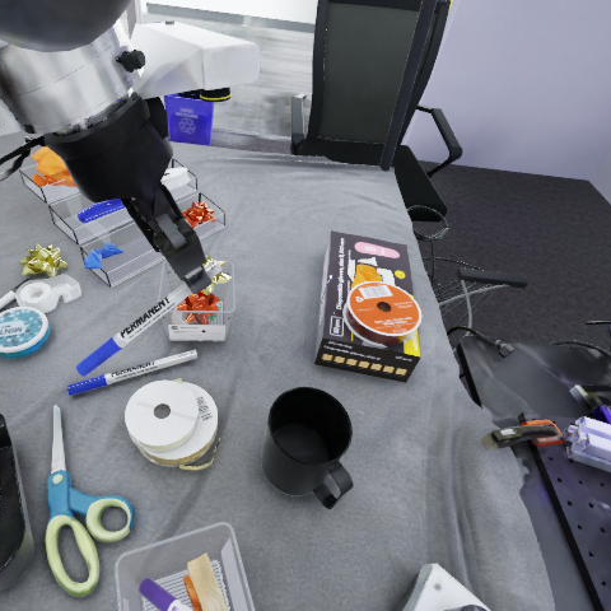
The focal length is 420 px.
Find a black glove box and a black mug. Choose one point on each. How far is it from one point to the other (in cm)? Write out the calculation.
Black glove box: pixel (400, 359), depth ≈ 55.1 cm
Black mug: pixel (309, 442), depth ≈ 47.2 cm
Difference across the image ≈ 15.5 cm
Depth difference = 55.1 − 47.2 = 7.9 cm
Straight-line distance = √(difference across the image² + depth difference²) = √(15.5² + 7.9²) = 17.4 cm
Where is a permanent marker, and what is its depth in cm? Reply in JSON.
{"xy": [158, 309], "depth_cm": 39.0}
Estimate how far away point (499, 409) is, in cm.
56.3
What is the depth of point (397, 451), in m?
0.512
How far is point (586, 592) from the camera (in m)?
0.423
